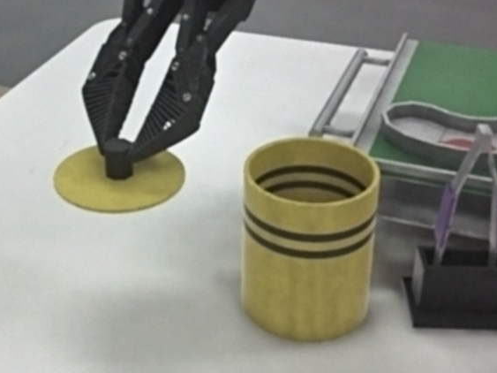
Prompt: Figure out the length of the tub at [303, 265]. Report lengths in cm.
Response: about 13.3 centimetres

Prompt: For a two-finger grasp, how wide is the tub at [303, 265]? Report lengths in cm.
Response: about 8.1 centimetres

Prompt: How far would I have to move to get from the forceps at [483, 144] to the tub at [303, 265] in a straight line? Report lengths in cm.
Response: about 13.0 centimetres

Prompt: How far does the camera sit from the tub at [303, 265]? Report lengths in cm.
Response: about 54.2 centimetres

